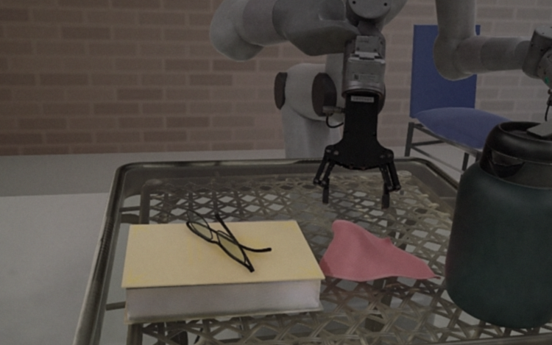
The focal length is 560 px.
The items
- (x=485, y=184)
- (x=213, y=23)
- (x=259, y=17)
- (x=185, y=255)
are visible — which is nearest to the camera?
(x=485, y=184)

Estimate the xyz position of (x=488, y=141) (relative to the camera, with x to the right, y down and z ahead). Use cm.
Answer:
(23.7, -3.4, 61.9)

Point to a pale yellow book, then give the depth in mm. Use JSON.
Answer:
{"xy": [200, 270], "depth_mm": 632}

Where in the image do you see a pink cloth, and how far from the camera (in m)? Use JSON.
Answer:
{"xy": [372, 260], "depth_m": 0.708}

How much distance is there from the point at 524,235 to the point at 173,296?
1.252 feet

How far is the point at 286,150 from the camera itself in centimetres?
158.1

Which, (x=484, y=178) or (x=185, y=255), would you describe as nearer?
(x=484, y=178)

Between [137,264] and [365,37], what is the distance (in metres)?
0.398

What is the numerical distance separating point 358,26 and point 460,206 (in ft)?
0.899

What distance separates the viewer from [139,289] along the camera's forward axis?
600 mm

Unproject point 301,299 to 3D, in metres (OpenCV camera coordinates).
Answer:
(0.029, 0.147, 0.643)

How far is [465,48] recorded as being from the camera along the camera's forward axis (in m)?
1.254

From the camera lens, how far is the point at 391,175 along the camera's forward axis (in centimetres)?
73.8

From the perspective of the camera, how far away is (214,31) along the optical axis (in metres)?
1.021

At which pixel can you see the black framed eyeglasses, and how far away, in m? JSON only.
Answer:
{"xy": [230, 246], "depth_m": 0.650}

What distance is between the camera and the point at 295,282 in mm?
633

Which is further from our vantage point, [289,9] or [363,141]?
[289,9]

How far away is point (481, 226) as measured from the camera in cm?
60.8

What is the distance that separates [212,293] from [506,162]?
1.148ft

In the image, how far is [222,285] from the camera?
0.618 m
